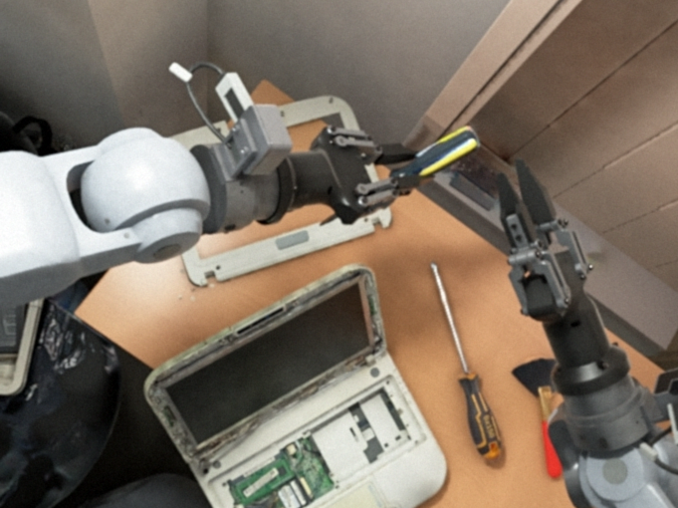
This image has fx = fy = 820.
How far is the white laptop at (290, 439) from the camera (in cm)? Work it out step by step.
Physical size ≈ 26.4 cm
Opposite edges: (202, 489), (401, 377)
Size in the image = √((401 - 202)² + (489 - 377)²) = 228 px
Distance from the camera = focal length · physical size / size in the image = 820 · 26.4 / 228 = 94.9 cm
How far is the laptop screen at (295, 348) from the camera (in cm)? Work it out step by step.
Physical size ≈ 23.4 cm
Opposite edges: (175, 417), (368, 307)
Size in the image = √((368 - 175)² + (417 - 307)²) = 222 px
Distance from the camera = focal length · physical size / size in the image = 820 · 23.4 / 222 = 86.4 cm
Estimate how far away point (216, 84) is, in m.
1.411
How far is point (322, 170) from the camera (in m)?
0.722
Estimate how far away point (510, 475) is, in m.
1.033
